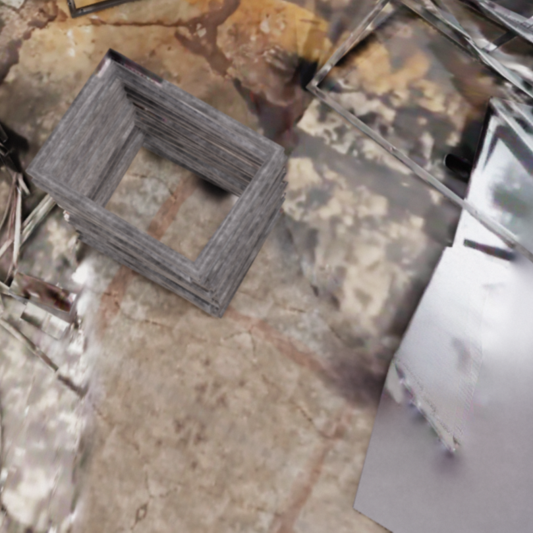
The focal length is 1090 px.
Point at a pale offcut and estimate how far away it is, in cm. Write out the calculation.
Position in the image: (53, 327)
Edge pixels: (24, 309), (65, 332)
Apparent size = sqrt((65 - 24)^2 + (332 - 309)^2) = 47 px
Real size ≈ 11.4 cm
Distance = focal length * real size / apparent size = 1090 * 11.4 / 47 = 264.4 cm
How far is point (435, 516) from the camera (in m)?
2.36
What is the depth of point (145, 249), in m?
2.06
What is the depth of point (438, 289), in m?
2.48
